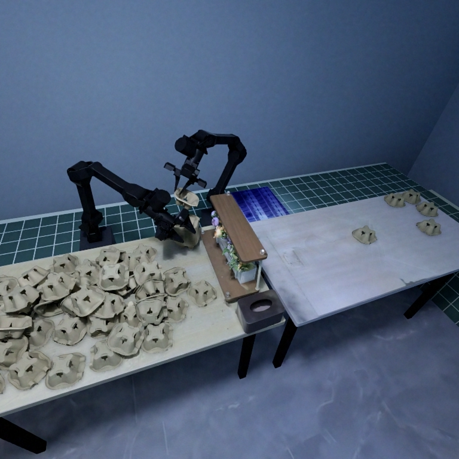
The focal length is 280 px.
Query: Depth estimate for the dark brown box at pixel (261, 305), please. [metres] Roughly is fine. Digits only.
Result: 1.10
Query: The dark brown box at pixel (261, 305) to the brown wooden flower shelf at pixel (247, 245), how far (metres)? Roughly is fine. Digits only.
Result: 0.27
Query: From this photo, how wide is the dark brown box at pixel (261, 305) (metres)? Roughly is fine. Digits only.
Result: 0.17
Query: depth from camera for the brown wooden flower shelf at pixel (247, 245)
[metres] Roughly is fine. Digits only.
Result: 1.01
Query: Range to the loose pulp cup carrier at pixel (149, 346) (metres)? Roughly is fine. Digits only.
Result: 0.94
